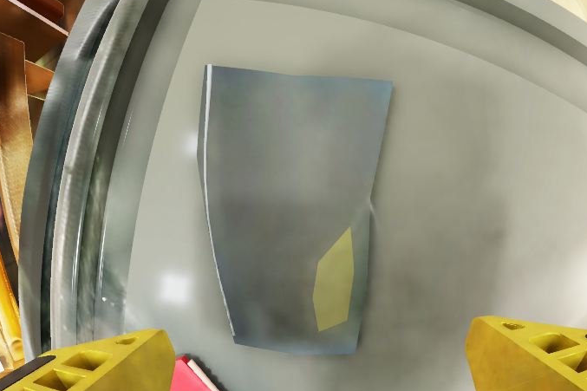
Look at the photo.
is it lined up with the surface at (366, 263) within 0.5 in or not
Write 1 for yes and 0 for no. 0
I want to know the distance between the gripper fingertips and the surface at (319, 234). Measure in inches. 2.5 in
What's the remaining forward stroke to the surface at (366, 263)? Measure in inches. 2.3 in
